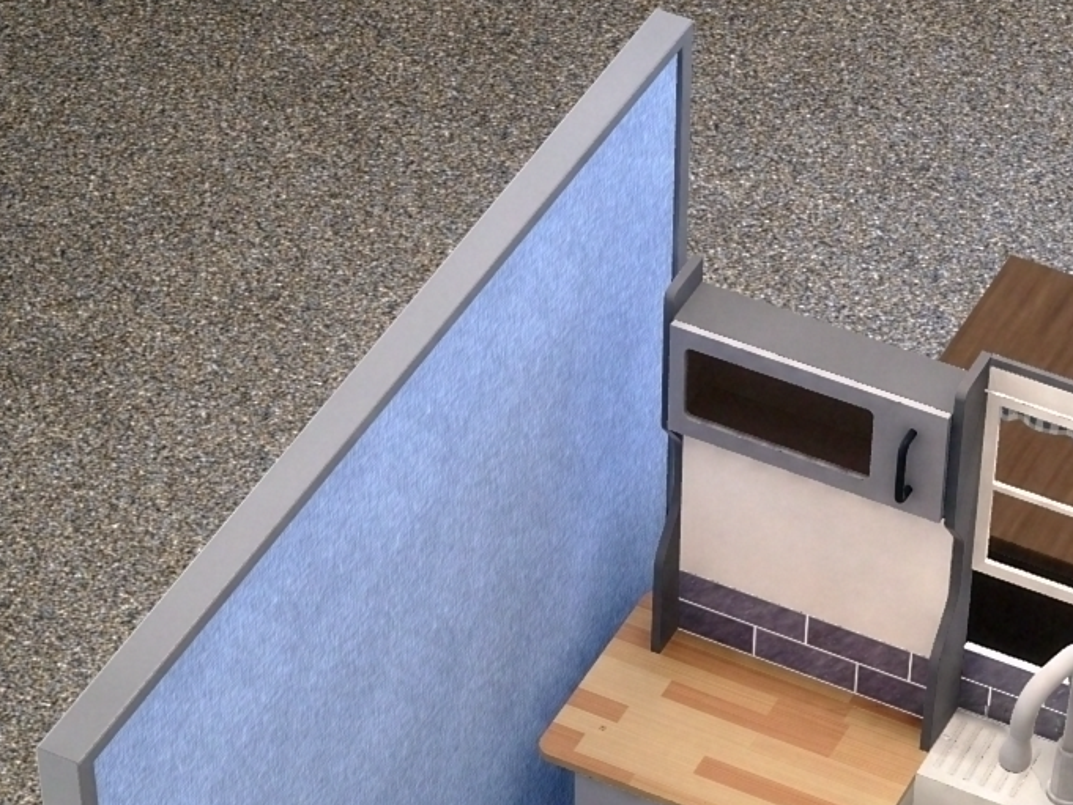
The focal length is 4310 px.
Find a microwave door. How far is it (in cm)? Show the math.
Position in the image: (727, 393)
Endpoints: (669, 372), (946, 469)
Apparent span = sqrt((946 - 669)^2 + (469 - 372)^2) = 293 px
True span: about 32.1 cm
Distance = focal length * true span / apparent span = 4310 * 32.1 / 293 = 472.2 cm
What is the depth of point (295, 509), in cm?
402.2
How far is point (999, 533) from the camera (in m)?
4.841
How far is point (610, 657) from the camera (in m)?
4.886
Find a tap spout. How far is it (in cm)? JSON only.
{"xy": [1020, 761], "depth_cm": 457.8}
